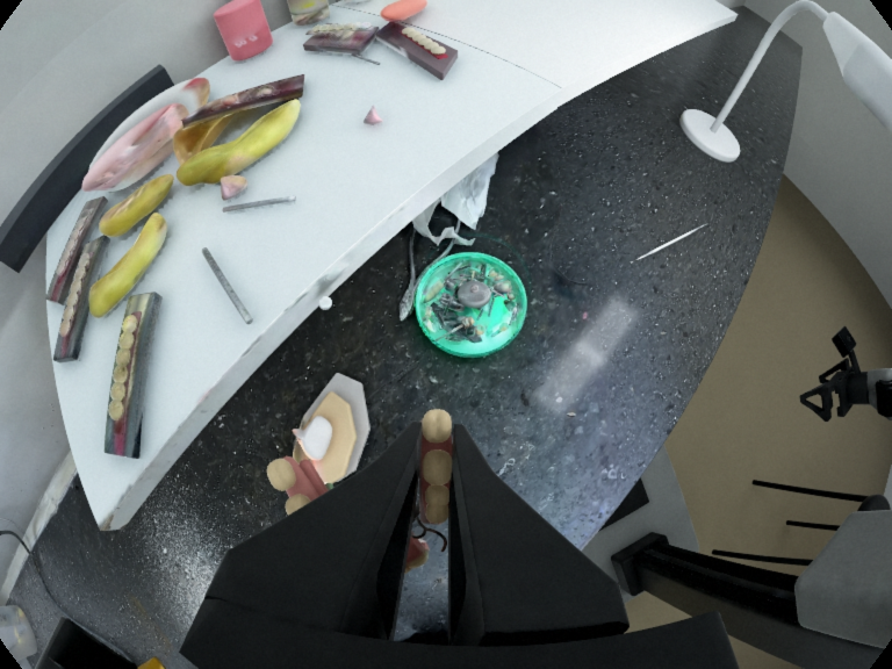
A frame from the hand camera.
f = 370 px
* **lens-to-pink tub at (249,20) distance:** 17cm.
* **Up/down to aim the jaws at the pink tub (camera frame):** Up.
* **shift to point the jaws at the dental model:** Left: 11cm; down: 15cm.
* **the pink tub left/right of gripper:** Left.
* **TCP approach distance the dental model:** 16cm.
